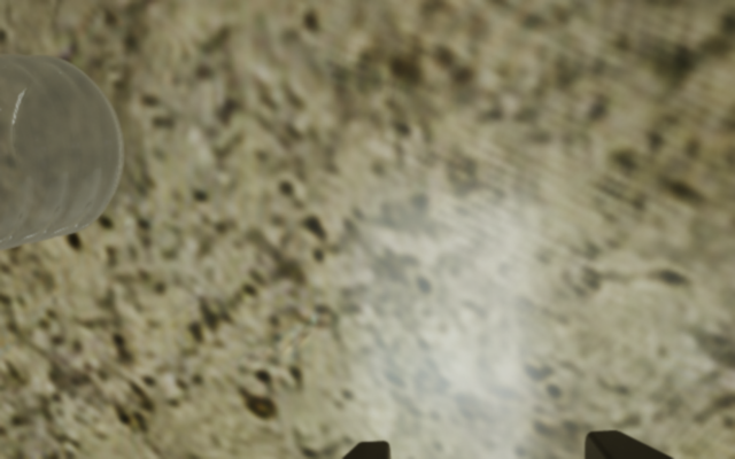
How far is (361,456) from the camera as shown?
3.81 inches

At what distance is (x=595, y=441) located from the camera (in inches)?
3.85

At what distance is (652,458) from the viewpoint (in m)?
0.090

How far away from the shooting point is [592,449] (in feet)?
0.324

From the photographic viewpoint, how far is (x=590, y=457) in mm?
100

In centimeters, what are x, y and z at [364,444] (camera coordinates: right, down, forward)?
(0.0, 2.8, 10.1)

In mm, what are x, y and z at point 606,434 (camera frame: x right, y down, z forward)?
(30, 26, 99)

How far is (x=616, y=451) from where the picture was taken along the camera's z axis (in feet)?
0.304

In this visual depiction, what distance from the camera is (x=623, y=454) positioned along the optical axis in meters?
0.091

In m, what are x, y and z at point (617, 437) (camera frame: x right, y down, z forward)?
(0.031, 0.026, 0.098)

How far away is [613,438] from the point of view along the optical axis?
97 millimetres

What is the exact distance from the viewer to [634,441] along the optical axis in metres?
0.096
